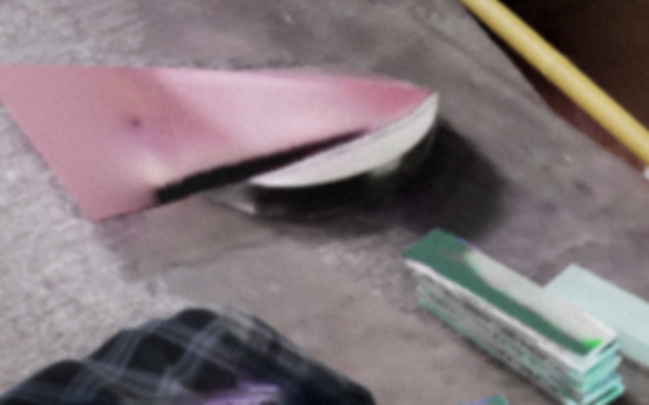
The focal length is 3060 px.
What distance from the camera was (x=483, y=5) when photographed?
1.83 metres

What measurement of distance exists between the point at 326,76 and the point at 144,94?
0.354 ft

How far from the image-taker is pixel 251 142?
5.515ft

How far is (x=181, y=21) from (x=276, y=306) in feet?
0.87

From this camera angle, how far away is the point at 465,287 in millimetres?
1568

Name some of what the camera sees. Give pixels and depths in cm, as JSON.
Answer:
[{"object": "stacked glass strip", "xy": [445, 255], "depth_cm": 158.8}, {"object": "long yellow rod", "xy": [497, 21], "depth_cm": 182.5}, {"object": "curved crescent block", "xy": [349, 174], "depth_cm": 167.0}, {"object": "tapered sheet", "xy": [126, 162], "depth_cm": 165.6}]

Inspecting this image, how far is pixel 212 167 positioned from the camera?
1660 millimetres

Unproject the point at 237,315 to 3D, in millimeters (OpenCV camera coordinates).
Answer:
(-44, 57, 1550)

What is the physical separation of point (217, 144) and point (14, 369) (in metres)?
0.20

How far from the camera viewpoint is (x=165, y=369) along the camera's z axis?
150.7cm

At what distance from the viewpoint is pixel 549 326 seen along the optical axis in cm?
155.0

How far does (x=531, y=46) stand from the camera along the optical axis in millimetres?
1804

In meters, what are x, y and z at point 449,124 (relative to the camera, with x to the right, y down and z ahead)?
(0.072, -0.045, 1.753)

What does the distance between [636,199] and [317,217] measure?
0.18 metres

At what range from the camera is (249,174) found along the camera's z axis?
5.439ft
